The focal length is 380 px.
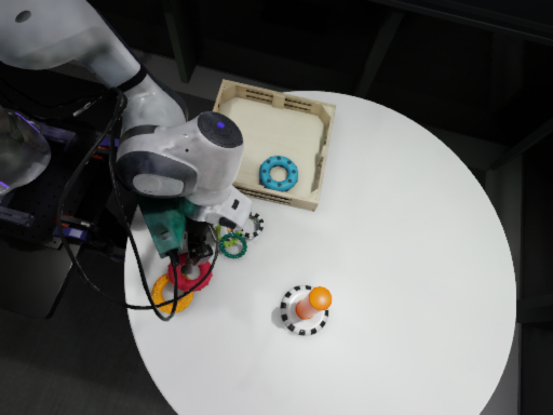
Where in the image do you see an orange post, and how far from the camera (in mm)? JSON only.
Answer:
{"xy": [308, 300], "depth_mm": 652}

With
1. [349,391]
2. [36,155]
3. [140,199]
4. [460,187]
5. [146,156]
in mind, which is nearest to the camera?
[146,156]

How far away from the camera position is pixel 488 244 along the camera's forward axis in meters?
0.922

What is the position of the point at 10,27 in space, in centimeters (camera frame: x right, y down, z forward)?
(-24.1, -16.3, 34.0)

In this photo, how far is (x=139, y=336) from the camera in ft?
2.540

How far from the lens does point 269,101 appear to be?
3.274ft

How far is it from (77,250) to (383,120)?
0.835 m

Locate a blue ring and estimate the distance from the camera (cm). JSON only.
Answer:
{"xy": [268, 183], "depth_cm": 89.5}

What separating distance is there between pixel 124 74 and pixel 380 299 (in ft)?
2.228

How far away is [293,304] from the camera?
801 millimetres

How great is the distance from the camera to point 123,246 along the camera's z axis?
1.374 m

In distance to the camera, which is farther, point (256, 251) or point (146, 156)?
point (256, 251)

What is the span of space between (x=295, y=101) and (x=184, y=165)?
53.5 cm

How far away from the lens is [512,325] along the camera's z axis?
855mm

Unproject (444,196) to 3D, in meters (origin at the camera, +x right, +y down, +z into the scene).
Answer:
(0.430, -0.029, 0.960)

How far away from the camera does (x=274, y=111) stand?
100.2 cm

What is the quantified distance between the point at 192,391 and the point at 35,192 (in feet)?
1.897

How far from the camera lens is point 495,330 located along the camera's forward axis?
0.847m

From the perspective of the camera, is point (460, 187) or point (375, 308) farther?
point (460, 187)
